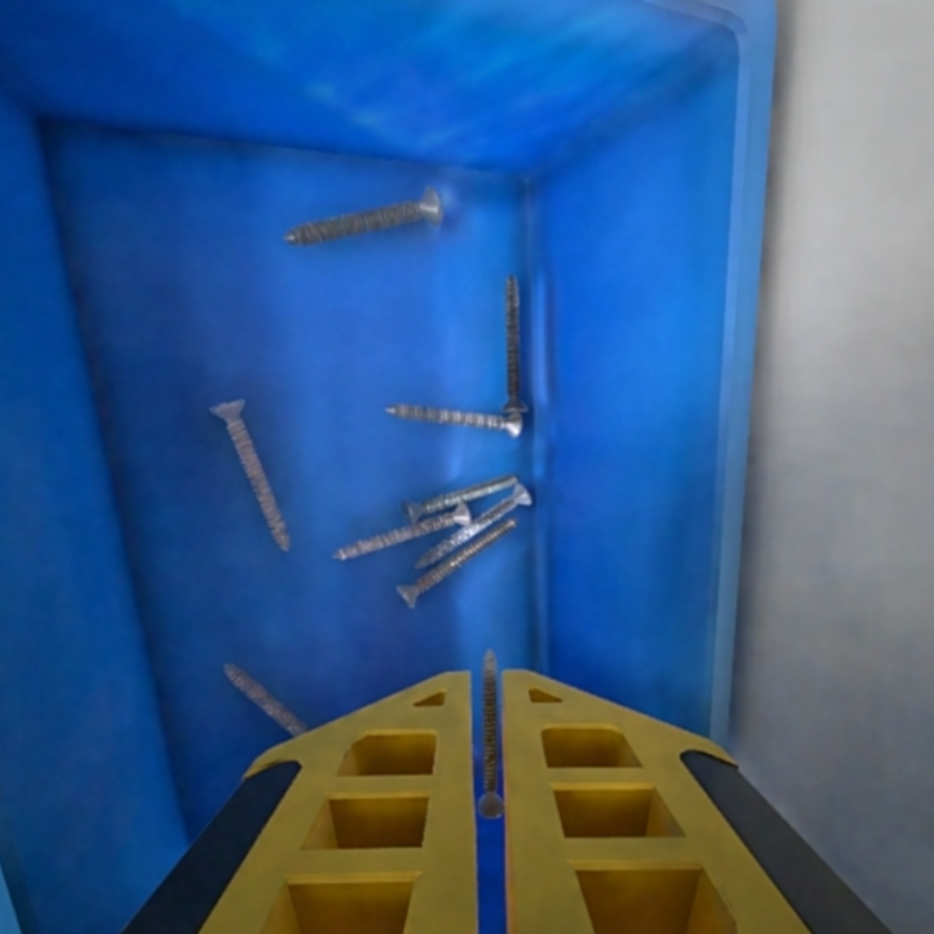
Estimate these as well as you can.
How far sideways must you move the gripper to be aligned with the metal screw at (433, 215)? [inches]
0.4 inches left.

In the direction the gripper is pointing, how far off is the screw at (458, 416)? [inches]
1.4 inches.

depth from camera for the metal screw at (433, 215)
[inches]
3.7 inches.

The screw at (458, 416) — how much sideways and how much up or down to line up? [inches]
0.2 inches left, 1.5 inches up.

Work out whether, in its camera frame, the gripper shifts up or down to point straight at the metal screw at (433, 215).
Up.

